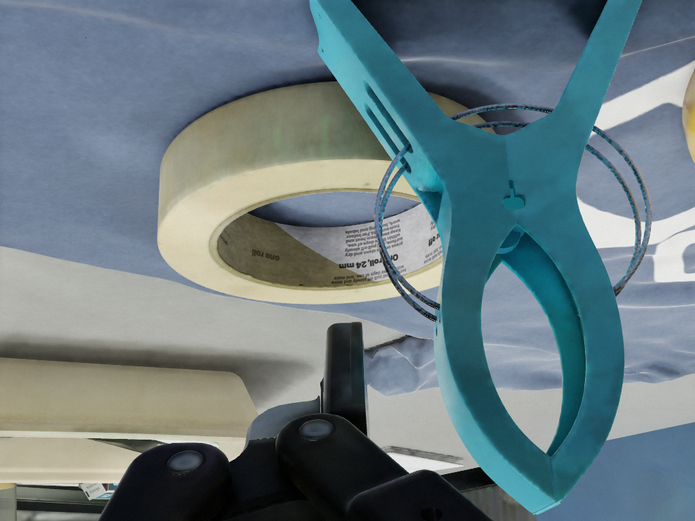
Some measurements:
Input: Tell me the distance between the camera and the teal clip near column 542, row 242. Spell it out.
Output: one hundred sixty-three millimetres
Input: What's the range from the camera to pixel column 379, row 161? Spell it out.
Output: two hundred fourteen millimetres
Input: Find the depth of pixel column 630, row 513. Spell it out.
Output: one thousand sixty-two millimetres
Input: How far does the camera sit from pixel column 196, row 211? Spell it out.
Output: two hundred thirty-six millimetres
